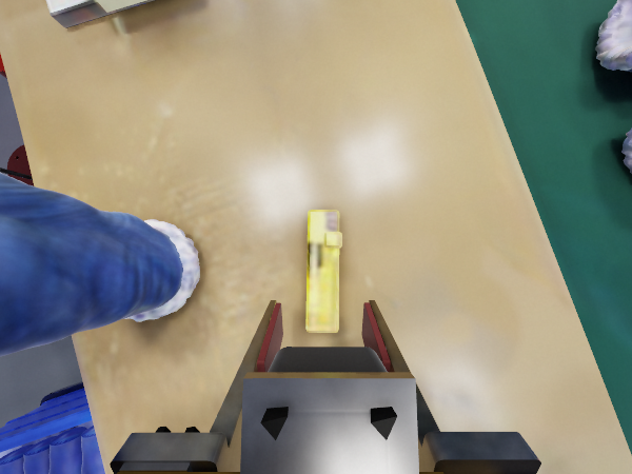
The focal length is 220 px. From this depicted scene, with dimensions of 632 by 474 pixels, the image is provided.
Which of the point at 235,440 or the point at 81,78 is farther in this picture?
the point at 81,78

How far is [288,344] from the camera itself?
0.172 metres

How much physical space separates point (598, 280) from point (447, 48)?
22.8cm

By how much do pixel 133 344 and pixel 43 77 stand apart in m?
0.233

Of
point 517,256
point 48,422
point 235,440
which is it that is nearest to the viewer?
point 235,440

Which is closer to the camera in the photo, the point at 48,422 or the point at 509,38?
the point at 509,38

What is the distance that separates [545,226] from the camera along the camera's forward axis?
180mm

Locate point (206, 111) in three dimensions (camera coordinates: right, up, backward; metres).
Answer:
(-0.089, 0.103, -0.188)

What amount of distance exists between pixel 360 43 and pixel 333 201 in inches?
5.37

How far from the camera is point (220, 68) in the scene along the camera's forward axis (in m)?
0.190

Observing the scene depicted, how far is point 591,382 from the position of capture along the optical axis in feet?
0.539

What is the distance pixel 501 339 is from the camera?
16.8cm

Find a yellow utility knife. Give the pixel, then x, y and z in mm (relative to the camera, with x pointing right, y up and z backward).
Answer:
(327, 257), at (9, -16, -166)

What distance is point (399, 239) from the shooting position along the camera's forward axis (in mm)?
176

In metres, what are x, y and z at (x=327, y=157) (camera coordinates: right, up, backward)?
(0.010, 0.064, -0.182)

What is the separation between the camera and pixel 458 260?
17.4 centimetres

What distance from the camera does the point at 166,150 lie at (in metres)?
0.186

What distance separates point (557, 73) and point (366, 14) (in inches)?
6.79

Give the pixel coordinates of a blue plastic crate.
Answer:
(68, 416)
